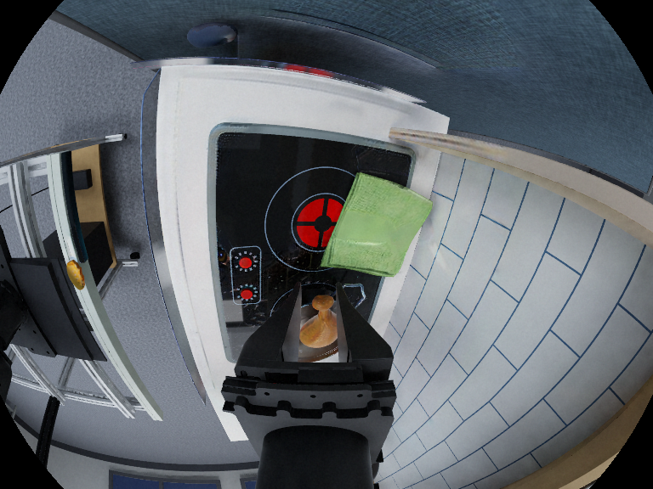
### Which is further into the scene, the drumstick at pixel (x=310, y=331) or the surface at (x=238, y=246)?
Farther: the drumstick at pixel (x=310, y=331)

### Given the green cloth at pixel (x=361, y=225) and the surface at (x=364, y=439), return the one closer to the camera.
The surface at (x=364, y=439), by the look of it.

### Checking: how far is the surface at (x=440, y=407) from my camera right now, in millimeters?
232mm or so.

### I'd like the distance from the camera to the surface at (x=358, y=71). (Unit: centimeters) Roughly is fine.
The camera is 38cm from the surface at (x=358, y=71).

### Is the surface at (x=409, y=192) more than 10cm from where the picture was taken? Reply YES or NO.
YES

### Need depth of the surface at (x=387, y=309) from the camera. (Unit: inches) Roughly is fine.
Depth: 13in.

